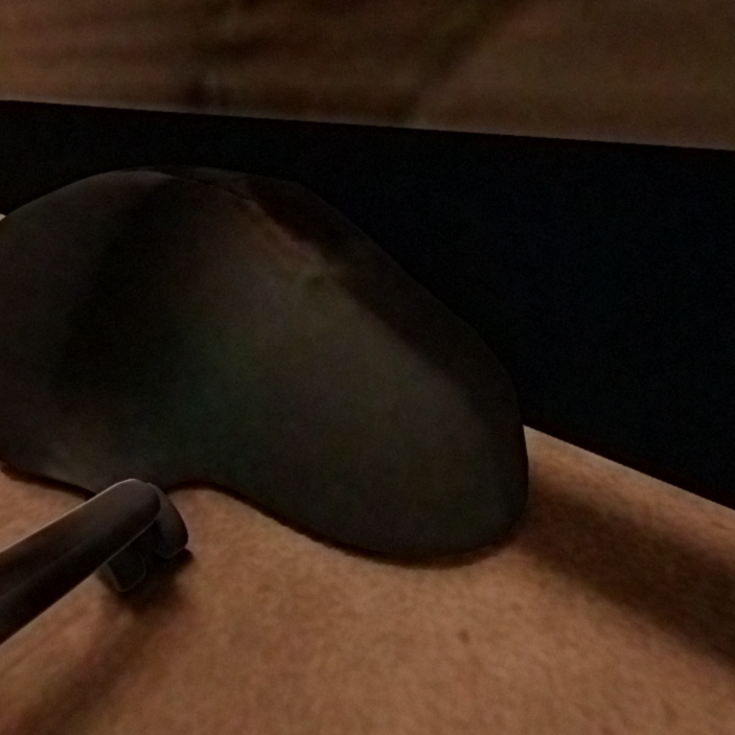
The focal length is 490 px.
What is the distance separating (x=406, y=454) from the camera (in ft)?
1.123

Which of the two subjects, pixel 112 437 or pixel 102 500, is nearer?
pixel 102 500

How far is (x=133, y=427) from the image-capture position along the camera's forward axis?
405 mm

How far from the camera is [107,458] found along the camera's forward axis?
404 mm

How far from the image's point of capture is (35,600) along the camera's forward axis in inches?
10.11

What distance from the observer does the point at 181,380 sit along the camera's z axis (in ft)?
1.315

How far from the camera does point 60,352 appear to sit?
367 mm

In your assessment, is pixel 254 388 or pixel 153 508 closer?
pixel 153 508

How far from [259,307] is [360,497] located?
0.158m

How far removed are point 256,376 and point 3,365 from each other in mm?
217

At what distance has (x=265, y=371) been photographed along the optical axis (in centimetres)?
36.0

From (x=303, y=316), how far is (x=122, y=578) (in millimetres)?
222

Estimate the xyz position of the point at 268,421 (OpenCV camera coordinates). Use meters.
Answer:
(-0.076, 0.041, 0.374)

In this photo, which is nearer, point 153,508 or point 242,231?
point 153,508

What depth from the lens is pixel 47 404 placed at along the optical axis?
40.1cm

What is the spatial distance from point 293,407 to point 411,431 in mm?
88

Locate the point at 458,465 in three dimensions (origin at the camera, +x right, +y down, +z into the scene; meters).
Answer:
(0.065, 0.070, 0.349)
